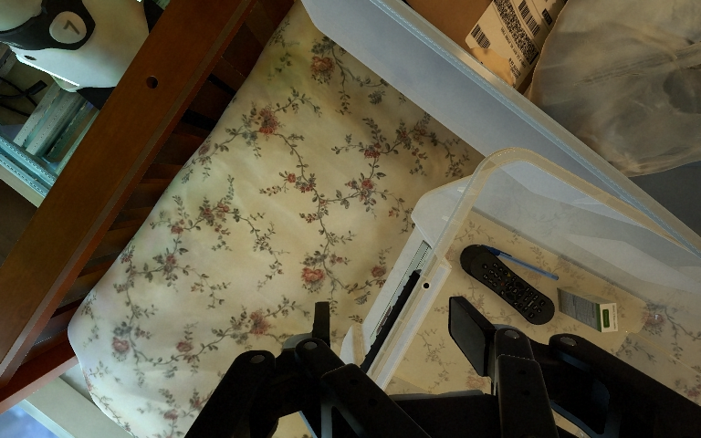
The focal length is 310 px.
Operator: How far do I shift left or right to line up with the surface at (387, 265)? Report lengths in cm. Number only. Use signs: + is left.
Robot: -7.2
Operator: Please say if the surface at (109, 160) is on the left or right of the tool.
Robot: left
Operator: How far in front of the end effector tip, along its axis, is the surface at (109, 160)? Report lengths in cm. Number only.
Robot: 25.7
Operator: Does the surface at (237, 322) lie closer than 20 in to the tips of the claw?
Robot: Yes
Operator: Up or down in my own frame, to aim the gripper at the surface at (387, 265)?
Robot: down
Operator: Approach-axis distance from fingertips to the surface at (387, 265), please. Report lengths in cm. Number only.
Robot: 35.4
